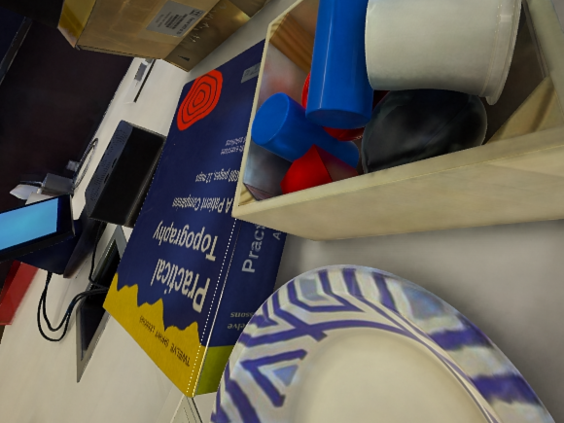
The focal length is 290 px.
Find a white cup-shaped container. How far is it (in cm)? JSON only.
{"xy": [449, 26], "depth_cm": 9.1}
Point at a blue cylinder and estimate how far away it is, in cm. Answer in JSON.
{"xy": [280, 137], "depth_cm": 13.9}
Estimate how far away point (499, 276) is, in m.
0.112
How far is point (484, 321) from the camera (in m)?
0.111
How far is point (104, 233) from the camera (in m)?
0.536
